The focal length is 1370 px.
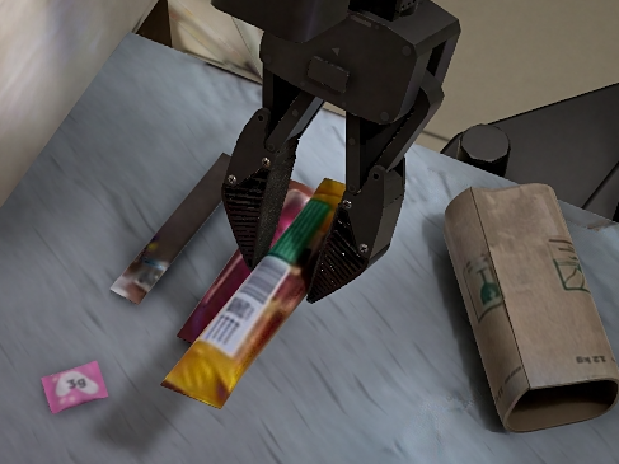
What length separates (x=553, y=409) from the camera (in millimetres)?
809

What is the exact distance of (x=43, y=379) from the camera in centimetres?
81.5

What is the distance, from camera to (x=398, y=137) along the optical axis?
2.209ft

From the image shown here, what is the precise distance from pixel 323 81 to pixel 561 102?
2.973ft

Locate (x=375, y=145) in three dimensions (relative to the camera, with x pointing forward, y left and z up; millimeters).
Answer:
(686, -33, 43)

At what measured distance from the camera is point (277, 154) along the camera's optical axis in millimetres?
709

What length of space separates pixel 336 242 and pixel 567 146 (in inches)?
32.54

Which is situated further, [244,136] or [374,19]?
[244,136]

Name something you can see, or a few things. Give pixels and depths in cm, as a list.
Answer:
- dark brown stick packet (160, 251): 86.1 cm
- brown cardboard tube (509, 317): 78.0 cm
- pink candy (81, 390): 80.7 cm

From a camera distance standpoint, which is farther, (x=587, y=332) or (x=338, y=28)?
(x=587, y=332)

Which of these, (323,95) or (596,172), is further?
(596,172)

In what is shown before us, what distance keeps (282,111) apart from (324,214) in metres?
0.080

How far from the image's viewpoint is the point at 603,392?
31.78 inches

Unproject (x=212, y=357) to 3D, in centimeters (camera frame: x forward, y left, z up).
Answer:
(70.6, 5.0, -6.5)

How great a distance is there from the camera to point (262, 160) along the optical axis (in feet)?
2.330

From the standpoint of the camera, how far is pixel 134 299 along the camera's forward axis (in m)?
0.845

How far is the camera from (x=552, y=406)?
81.1 centimetres

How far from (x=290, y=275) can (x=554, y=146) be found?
80.5 centimetres
